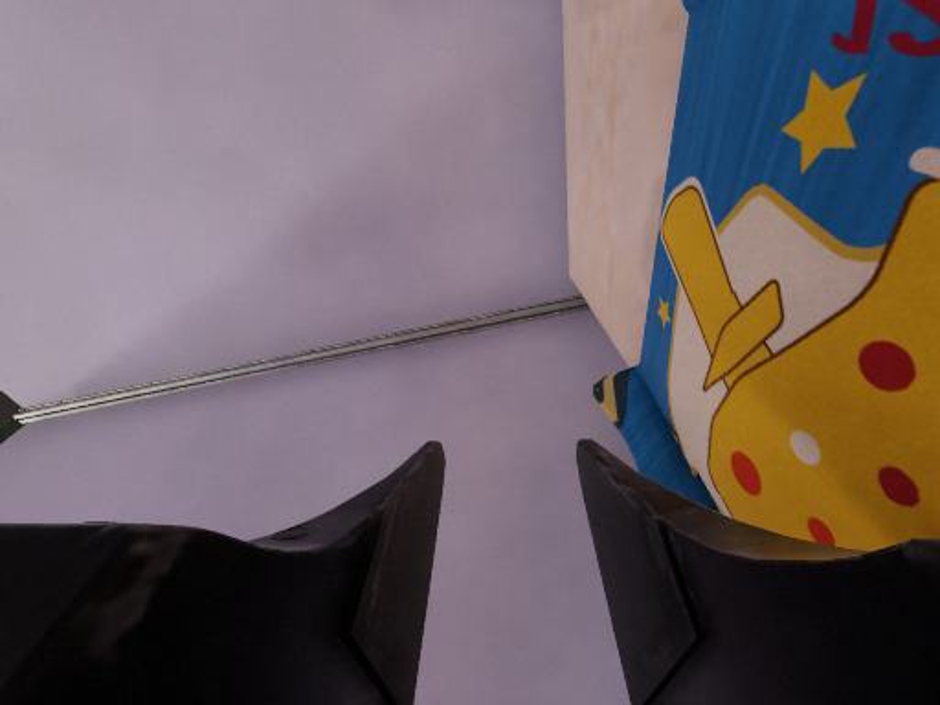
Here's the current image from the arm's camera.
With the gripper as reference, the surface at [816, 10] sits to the right.
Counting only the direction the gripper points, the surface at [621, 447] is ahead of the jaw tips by 0.15 metres.
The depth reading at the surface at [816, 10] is 0.11 metres.
